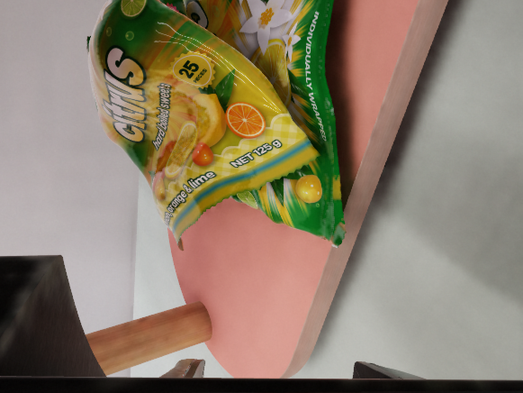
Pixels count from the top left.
Distance between end-effector fingertips and point (416, 232) in m?
Answer: 0.100
Say how far the tool tip is from the green yellow candy bag near (156, 95). Give it in m.
Answer: 0.133
Point (257, 100): lateral and vertical shift needed to align the TCP in m?
Answer: left by 0.004, up by 0.050
Is point (126, 114) positioned less than 0.3 m from the arm's fingertips? Yes or no?
Answer: yes
How far does the arm still need to advance before the fingertips are even with point (257, 100) in m?
Answer: 0.077
